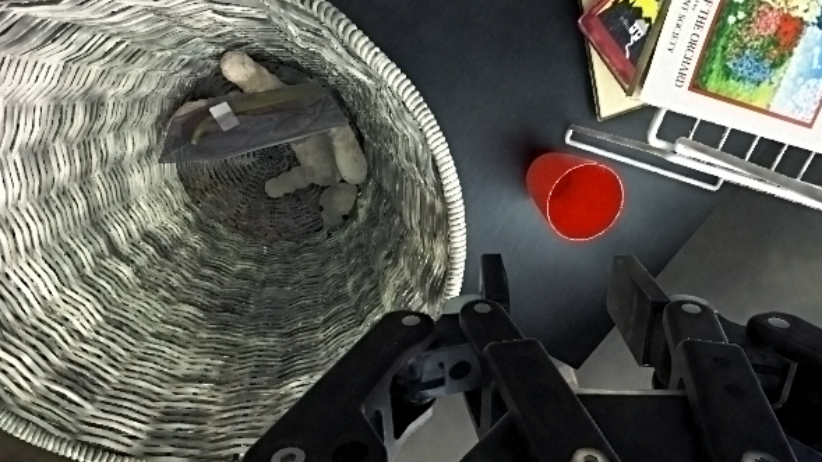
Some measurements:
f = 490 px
Of the red cup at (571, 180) and the grey translucent packet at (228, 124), the one the claw is nearest to is the grey translucent packet.
Of the spot at (349, 317) and the spot at (430, 49), the one the claw is nearest to is the spot at (349, 317).
Measured left/right from the fingertips, the grey wicker basket seen at (133, 3) sits 7.5in to the left.
For the fingertips to be even with the grey wicker basket seen at (133, 3), the arm must advance 4.0in.
